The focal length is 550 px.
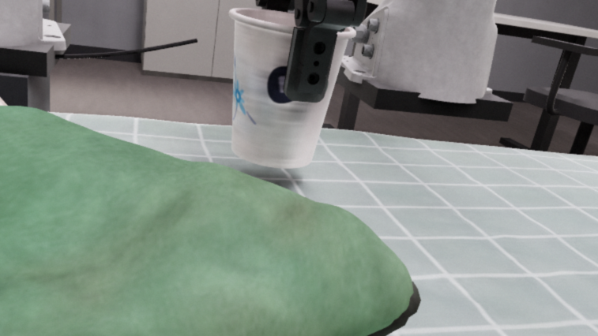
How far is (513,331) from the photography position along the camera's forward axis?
23.4 centimetres

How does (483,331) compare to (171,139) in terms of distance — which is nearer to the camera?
(483,331)

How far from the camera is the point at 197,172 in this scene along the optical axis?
19.6 centimetres

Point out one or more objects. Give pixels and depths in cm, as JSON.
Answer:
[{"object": "crumpled green towel", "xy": [103, 274], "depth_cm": 14.7}]

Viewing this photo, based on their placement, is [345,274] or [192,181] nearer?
[345,274]

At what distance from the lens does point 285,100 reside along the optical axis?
311 millimetres

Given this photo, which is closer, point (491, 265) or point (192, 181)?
point (192, 181)

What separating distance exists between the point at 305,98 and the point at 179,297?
175 millimetres

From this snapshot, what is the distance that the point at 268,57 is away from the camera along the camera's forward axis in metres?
0.302

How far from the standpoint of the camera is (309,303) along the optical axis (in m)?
0.158

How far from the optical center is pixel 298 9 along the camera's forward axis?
0.912ft

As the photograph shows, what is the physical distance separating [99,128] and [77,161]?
220 millimetres

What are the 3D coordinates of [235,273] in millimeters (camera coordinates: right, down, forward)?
(-18, 30, 157)

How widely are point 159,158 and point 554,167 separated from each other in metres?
0.376

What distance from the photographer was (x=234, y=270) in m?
0.159

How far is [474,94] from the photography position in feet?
2.077

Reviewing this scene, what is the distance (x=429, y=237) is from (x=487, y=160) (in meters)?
0.183

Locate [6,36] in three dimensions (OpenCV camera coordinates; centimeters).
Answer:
(-26.6, -11.9, 50.1)
